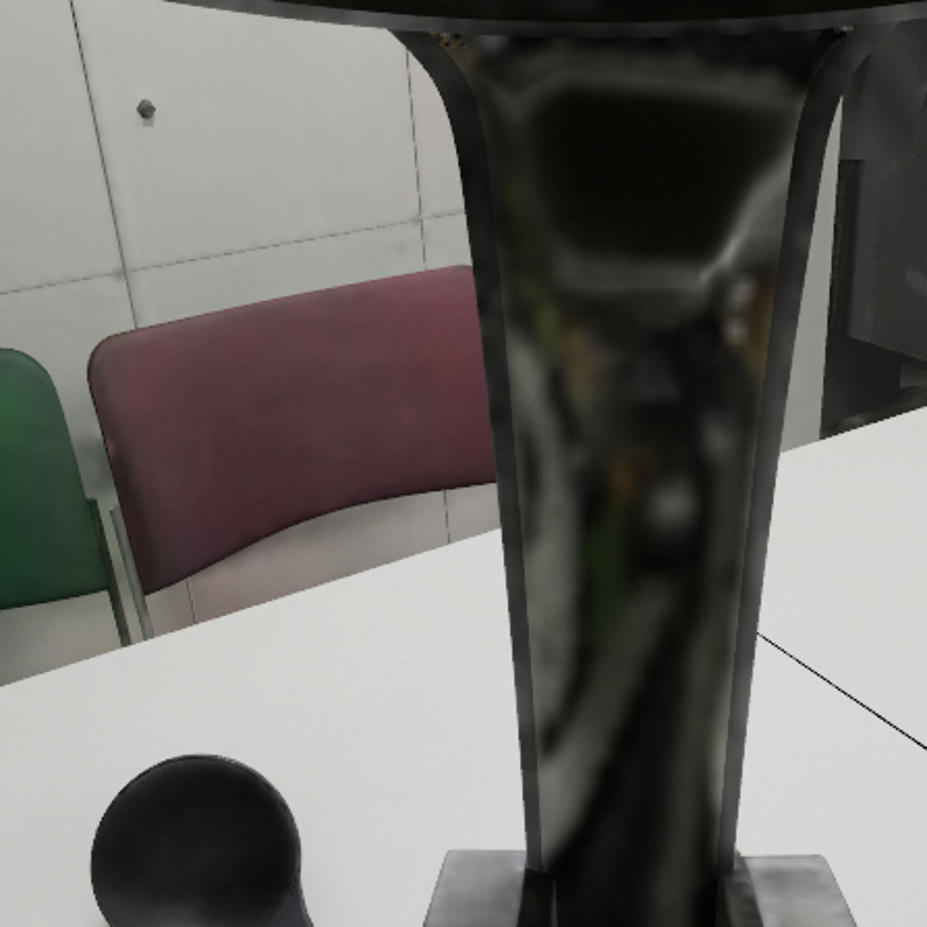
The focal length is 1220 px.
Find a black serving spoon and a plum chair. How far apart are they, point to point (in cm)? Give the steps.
Black serving spoon: at (179, 890), depth: about 55.9 cm
Plum chair: at (254, 451), depth: about 130.7 cm
Offset in the image plane: about 29.9 cm
Depth offset = 130.7 - 55.9 = 74.8 cm
Straight-line distance = sqrt(offset in the image plane^2 + depth offset^2) = sqrt(29.9^2 + 74.8^2) = 80.6 cm
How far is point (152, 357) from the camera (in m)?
1.206
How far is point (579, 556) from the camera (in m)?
0.060
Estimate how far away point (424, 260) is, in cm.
168.1
